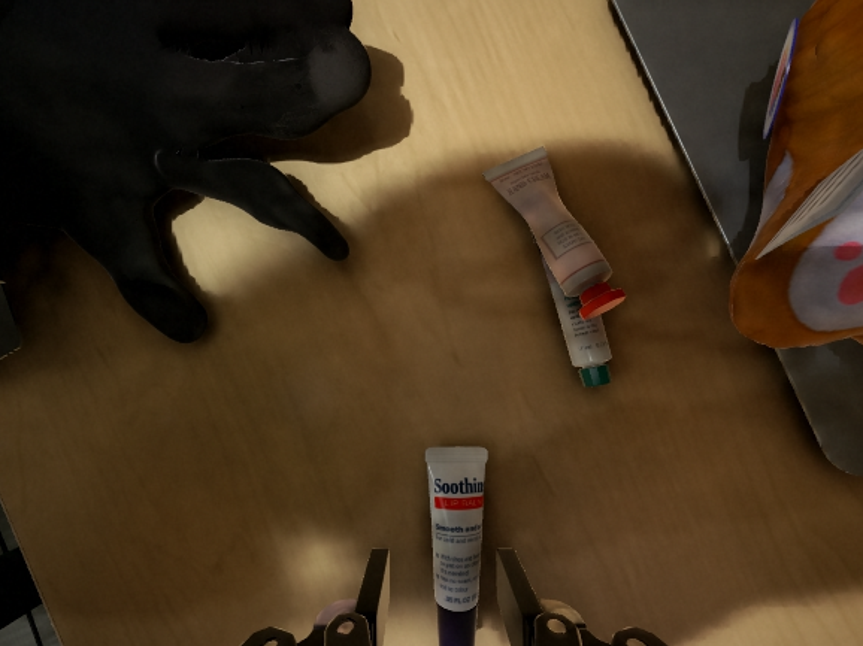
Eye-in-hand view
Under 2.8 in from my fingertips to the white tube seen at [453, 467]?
yes
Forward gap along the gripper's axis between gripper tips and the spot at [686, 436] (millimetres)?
9 mm
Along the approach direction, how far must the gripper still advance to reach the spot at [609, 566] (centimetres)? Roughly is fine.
1 cm
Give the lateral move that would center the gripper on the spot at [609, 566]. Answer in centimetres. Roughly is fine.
right: 8 cm
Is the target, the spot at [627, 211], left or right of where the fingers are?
right
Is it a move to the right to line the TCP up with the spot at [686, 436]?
yes
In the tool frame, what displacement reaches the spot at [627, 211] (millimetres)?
right: 84 mm, then up: 155 mm, then forward: 8 mm
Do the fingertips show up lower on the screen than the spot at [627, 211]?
yes
